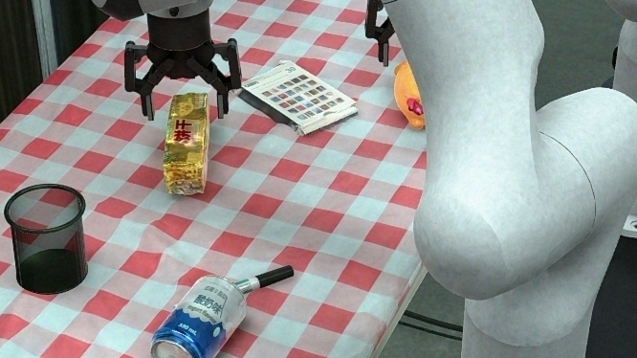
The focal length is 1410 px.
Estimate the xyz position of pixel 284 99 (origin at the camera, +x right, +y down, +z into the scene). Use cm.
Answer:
(-4.6, -10.8, 190.4)

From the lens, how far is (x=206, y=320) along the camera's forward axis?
146.6cm

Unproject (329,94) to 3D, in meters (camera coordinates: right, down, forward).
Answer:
(0.015, -0.115, 1.914)

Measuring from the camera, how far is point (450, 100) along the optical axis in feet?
3.645

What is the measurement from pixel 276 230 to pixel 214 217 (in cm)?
8.0

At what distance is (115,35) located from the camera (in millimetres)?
2075

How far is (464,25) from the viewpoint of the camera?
1094 mm

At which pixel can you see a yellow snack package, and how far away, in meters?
(193,109), 1.818 meters

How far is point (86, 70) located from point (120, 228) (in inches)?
15.11

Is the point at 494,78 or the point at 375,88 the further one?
the point at 375,88

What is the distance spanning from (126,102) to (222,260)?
0.379 meters

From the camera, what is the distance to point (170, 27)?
166.0 centimetres

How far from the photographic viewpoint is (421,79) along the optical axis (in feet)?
3.717

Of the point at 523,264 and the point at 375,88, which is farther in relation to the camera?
the point at 375,88

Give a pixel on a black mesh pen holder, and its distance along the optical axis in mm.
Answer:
[54, 224], 1635 mm

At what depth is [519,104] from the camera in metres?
1.098

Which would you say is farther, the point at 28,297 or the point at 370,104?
the point at 370,104

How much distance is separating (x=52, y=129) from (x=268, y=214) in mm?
351

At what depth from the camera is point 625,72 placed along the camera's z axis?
63.32 inches

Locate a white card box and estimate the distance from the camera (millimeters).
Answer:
[292,88], 1926 millimeters
